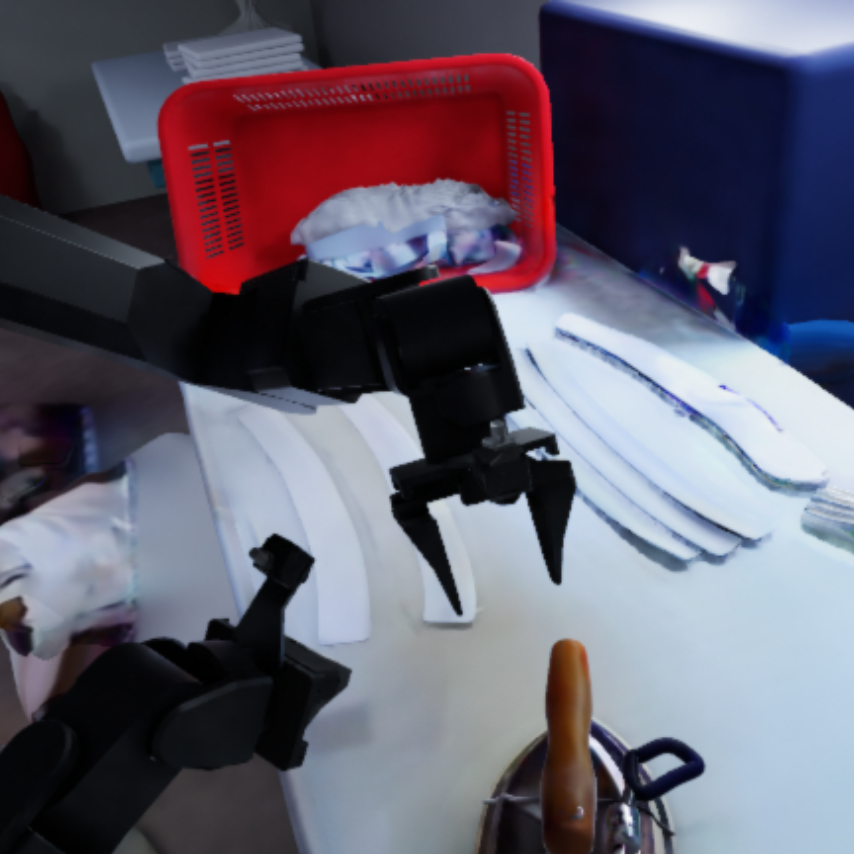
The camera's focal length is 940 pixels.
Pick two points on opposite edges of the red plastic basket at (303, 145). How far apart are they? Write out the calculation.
Actual span ≈ 58.2 cm
Opposite edges: (170, 203), (553, 168)
Span in the image = √((553 − 170)² + (203 − 168)²) = 385 px
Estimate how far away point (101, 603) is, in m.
1.535
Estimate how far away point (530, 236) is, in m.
1.502
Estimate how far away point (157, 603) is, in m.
1.525
